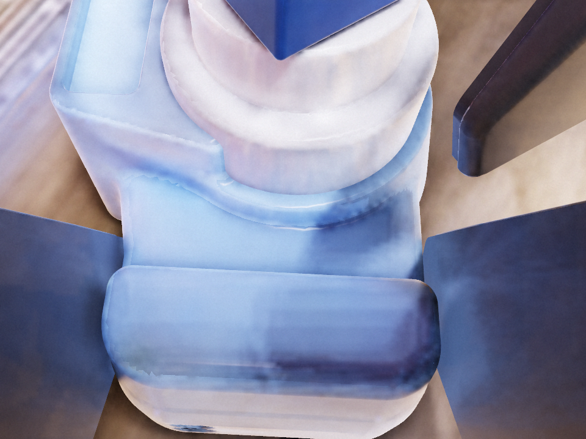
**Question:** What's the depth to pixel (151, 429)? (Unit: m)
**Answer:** 0.09 meters

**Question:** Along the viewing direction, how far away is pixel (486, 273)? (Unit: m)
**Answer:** 0.07 meters

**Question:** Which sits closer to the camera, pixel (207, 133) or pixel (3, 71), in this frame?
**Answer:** pixel (207, 133)

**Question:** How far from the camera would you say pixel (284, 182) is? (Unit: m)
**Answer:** 0.08 meters

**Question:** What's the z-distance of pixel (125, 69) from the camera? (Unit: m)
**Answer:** 0.08 meters

